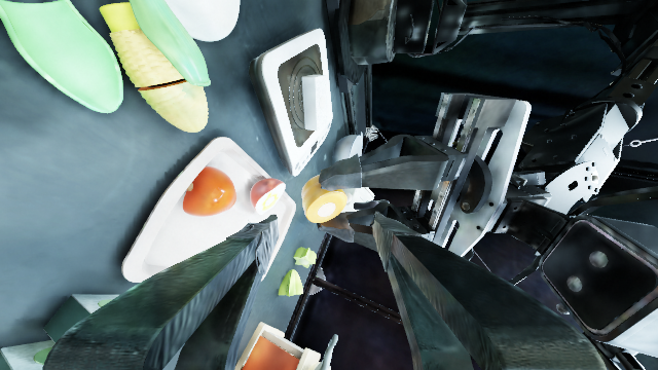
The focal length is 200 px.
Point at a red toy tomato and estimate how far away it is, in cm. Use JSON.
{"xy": [197, 200], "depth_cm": 18.5}
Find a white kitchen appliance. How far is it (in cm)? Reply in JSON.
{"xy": [293, 146], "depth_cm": 28.4}
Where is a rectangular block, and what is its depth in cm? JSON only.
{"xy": [314, 94], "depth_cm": 26.6}
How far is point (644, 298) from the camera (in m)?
0.077
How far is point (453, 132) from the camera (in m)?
0.158
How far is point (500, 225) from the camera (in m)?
0.138
